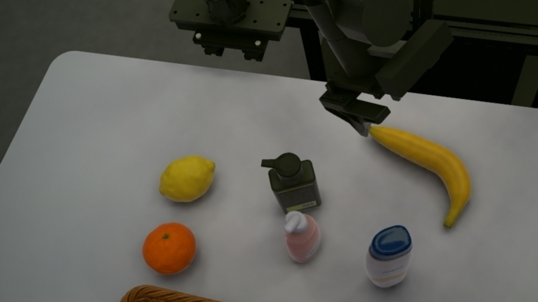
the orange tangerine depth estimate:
83.5 cm
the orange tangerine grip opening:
7.3 cm
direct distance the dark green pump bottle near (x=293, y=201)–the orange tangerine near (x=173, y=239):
17.2 cm
